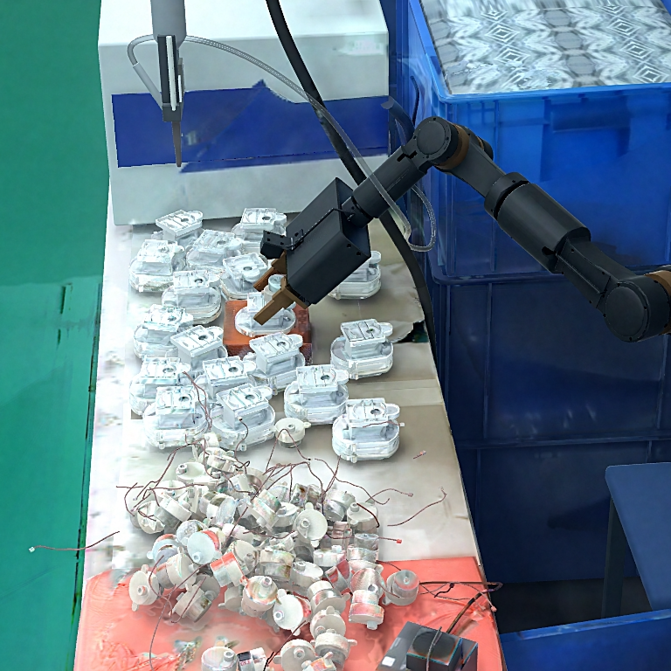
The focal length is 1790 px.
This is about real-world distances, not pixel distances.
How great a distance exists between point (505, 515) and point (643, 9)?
805mm

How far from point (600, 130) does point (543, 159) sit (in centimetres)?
8.8

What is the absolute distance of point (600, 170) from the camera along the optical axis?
2484 mm

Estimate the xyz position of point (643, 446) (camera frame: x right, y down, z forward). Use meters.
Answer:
(0.473, 0.170, 2.743)

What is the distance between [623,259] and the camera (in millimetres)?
2563

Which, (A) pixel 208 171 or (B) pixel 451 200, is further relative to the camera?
(B) pixel 451 200

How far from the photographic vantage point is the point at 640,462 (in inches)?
108.66

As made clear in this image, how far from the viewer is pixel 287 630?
5.503 ft

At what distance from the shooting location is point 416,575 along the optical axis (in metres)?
1.700

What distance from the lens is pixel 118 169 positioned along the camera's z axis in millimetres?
2299

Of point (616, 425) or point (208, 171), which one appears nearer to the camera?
point (208, 171)

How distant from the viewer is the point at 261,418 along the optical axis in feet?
6.340

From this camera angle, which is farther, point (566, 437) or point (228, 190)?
point (566, 437)

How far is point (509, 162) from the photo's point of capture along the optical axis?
2.466 metres

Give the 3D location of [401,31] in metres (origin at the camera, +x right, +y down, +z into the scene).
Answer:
(0.109, -0.502, 2.957)

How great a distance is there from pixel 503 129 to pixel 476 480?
59.7 centimetres

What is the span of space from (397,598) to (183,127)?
815 mm
